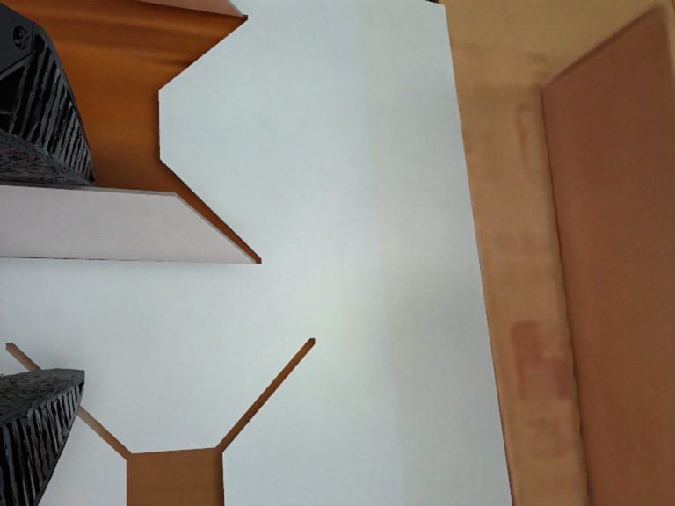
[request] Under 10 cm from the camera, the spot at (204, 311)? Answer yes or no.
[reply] No
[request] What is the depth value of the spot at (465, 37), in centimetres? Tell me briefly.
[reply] I'd estimate 28.0 cm.
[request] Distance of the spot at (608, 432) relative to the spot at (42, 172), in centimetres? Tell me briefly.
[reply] About 18.7 cm apart.
